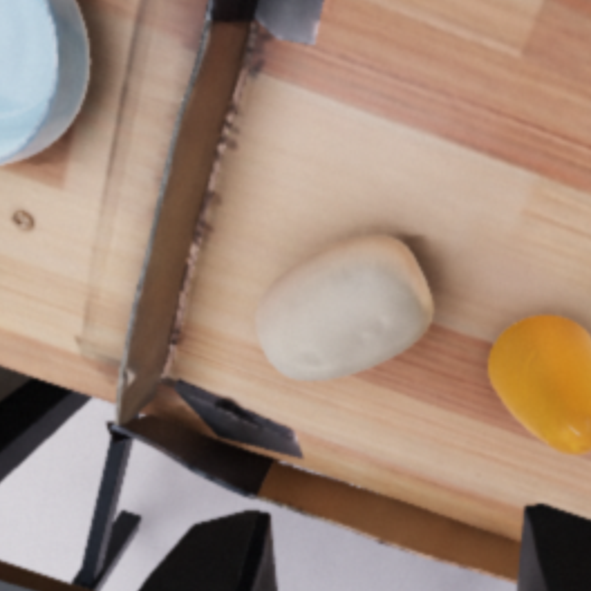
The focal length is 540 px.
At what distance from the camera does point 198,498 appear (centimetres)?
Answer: 92.1 centimetres.
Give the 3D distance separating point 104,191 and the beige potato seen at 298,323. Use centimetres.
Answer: The distance is about 8.7 centimetres.
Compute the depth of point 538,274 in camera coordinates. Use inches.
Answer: It's roughly 6.8 inches from the lens.
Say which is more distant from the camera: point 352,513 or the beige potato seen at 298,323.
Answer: Point 352,513 is farther.
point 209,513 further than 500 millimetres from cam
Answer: yep
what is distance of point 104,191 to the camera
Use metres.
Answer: Around 0.194 metres.
